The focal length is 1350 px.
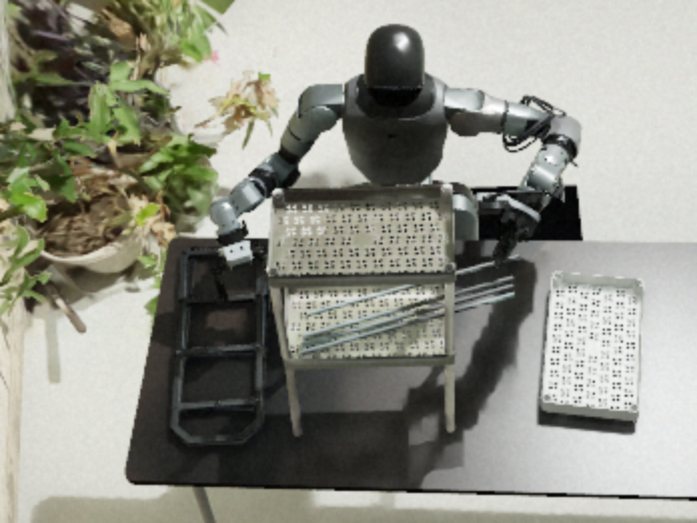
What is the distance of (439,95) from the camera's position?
101.27 inches

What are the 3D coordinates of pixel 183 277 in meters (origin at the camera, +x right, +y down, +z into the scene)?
(-0.344, 0.033, 2.800)

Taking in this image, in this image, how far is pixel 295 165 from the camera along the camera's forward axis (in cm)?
271.1

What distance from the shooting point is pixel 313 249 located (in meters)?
2.223

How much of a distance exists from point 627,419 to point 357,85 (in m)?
0.807

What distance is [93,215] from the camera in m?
3.640

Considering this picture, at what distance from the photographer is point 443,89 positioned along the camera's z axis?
258.2 centimetres

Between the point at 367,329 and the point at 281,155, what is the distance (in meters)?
0.466

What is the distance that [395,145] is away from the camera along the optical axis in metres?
2.610

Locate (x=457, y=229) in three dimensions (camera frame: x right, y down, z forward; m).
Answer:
(0.236, -0.070, 2.923)

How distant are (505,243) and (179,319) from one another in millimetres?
727

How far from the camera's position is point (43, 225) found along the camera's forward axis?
364.7 centimetres

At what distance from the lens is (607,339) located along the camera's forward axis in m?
2.649

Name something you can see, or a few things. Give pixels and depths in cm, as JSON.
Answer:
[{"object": "white perforated panel", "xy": [629, 285], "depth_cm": 270.9}, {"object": "white shelf rack", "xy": [307, 283], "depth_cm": 217.3}]
